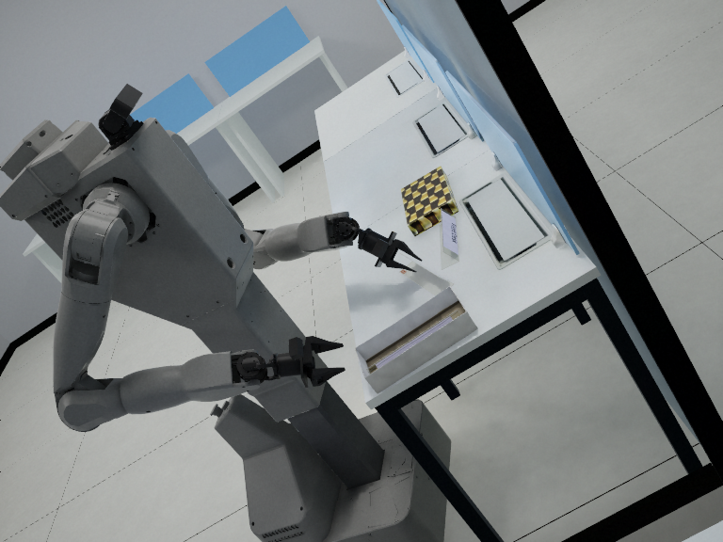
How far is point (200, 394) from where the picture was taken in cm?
185.5

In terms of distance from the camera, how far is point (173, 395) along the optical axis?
185.9 cm

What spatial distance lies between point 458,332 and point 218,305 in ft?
2.12

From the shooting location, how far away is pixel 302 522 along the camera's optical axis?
7.413ft

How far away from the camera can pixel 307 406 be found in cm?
221.2

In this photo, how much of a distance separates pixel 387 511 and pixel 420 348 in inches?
27.39

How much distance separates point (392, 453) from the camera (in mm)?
2435

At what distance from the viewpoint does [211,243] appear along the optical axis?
1955mm

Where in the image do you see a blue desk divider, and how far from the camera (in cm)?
(438, 68), 250.7 cm

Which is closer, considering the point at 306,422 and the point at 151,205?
the point at 151,205

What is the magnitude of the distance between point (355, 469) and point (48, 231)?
1.10 m

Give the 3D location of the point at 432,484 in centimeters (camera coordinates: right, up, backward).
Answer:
(21.5, -64.4, -237.6)

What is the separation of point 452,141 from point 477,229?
2.265 ft

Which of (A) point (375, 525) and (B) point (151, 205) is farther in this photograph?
(A) point (375, 525)

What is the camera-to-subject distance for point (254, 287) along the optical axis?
2.16 metres

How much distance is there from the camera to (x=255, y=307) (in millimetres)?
2125

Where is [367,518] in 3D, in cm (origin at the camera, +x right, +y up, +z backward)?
(1.8, -71.3, -226.9)

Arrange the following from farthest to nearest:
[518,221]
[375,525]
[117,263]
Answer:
1. [375,525]
2. [518,221]
3. [117,263]
